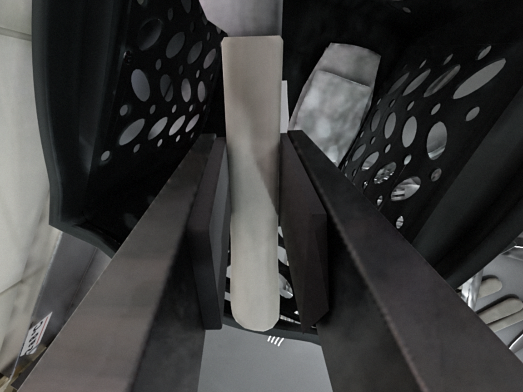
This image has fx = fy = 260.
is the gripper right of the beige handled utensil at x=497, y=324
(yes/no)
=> No
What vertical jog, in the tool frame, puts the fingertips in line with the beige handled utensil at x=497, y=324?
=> 276 mm down
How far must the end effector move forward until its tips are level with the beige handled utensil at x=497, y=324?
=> About 136 mm
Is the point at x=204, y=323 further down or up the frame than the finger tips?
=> Down
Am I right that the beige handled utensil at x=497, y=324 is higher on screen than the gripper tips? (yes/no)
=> No
